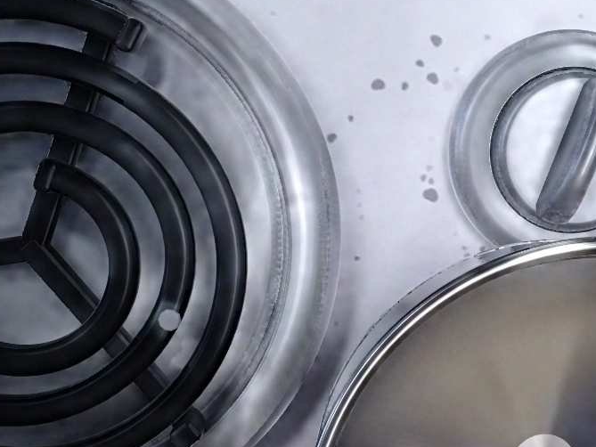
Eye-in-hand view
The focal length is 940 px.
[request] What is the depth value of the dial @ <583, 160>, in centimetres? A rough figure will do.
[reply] Close to 19 centimetres.
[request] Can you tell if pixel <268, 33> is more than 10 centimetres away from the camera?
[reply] yes
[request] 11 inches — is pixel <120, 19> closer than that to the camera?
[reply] yes
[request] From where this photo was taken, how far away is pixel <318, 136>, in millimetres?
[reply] About 206 millimetres from the camera.
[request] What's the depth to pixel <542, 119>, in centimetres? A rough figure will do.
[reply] About 20 centimetres.
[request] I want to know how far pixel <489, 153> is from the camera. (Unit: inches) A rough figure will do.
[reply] 8 inches or so.
